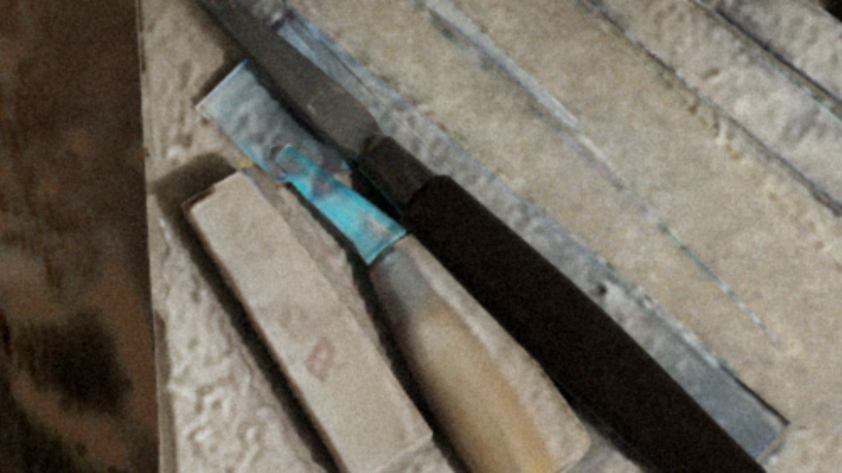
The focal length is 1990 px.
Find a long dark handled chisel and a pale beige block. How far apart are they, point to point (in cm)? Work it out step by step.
Long dark handled chisel: pixel (650, 394), depth ≈ 74.3 cm
Pale beige block: pixel (295, 295), depth ≈ 78.6 cm
Gap in the image plane ≈ 13.5 cm
Depth gap = 78.6 - 74.3 = 4.3 cm
Straight-line distance = √(gap in the image plane² + depth gap²) = √(13.5² + 4.3²) = 14.2 cm
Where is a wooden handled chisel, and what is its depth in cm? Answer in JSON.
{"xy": [499, 399], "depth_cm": 76.0}
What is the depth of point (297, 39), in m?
0.814
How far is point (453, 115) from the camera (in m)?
0.810
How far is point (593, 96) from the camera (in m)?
0.803
